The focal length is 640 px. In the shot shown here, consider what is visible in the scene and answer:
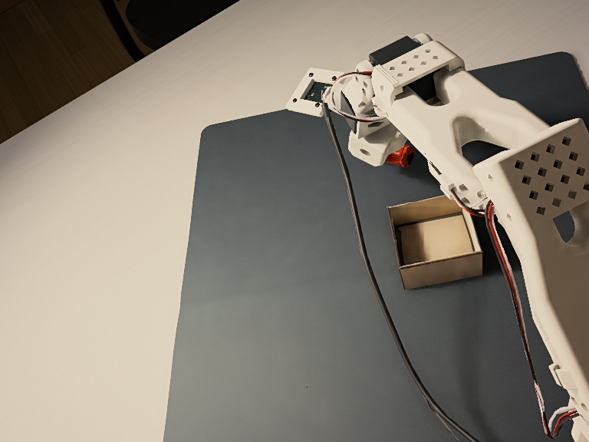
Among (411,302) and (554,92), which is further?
(554,92)

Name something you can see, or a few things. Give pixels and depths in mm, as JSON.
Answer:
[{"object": "beige cardboard box", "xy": [436, 244], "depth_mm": 536}]

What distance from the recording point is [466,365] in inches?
18.63

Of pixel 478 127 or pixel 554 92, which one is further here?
pixel 554 92

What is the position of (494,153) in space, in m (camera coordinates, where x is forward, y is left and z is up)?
(0.586, -0.184, 0.062)

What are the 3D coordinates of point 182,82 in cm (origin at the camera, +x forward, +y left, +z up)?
(78.8, 13.8, 17.1)

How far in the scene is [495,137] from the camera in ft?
1.186

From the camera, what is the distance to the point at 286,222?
60.3 centimetres

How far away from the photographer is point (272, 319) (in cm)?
54.3

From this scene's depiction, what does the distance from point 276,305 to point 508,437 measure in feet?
0.698

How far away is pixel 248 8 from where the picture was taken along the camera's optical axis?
850mm

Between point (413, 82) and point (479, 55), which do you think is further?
point (479, 55)

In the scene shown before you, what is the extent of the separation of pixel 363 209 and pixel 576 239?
0.290 meters

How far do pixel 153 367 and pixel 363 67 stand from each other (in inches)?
12.26

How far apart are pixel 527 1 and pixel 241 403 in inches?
20.86

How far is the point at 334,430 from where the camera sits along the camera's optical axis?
47.0cm

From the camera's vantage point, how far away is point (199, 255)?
608 millimetres

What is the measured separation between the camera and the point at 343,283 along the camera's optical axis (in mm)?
546
